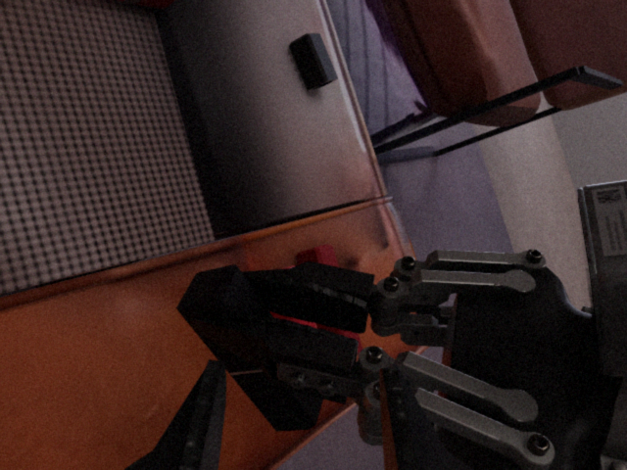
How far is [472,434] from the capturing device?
0.17 m

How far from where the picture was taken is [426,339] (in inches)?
9.00

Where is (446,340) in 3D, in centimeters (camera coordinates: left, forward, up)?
(-4.9, 21.9, -3.9)

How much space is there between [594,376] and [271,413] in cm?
12.1

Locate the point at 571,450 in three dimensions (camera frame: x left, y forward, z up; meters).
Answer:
(-0.074, 0.170, -0.062)

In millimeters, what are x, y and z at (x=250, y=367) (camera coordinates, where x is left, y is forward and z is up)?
(24, 222, -50)

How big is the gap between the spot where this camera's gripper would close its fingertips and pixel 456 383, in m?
0.07

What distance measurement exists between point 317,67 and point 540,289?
288 millimetres

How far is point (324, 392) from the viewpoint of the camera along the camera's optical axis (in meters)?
0.20

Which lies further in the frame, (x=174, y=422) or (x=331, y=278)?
(x=331, y=278)

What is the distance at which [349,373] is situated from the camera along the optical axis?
0.622 feet

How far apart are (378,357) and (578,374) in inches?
2.48

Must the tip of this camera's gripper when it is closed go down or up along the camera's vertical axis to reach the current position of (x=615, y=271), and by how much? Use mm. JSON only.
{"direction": "up", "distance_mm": 21}

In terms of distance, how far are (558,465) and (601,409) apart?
2.3cm

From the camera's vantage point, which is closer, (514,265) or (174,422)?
(174,422)

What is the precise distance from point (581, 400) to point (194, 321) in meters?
0.13

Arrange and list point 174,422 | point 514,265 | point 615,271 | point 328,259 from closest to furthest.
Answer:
point 174,422
point 615,271
point 514,265
point 328,259

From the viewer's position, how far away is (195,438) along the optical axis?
0.337ft

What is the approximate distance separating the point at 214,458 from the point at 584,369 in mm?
128

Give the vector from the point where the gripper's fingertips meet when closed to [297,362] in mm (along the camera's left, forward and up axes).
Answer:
(3, 61, -12)

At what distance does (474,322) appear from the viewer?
0.20 m

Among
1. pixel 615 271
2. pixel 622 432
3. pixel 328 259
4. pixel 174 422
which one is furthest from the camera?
pixel 328 259

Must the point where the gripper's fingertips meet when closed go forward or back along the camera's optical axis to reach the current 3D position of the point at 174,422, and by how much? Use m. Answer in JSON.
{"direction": "back", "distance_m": 0.022}

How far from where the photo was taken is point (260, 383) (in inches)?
8.96

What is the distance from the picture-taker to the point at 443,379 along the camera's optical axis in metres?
0.18

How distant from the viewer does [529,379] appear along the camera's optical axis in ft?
0.61

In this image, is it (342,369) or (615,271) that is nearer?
(615,271)
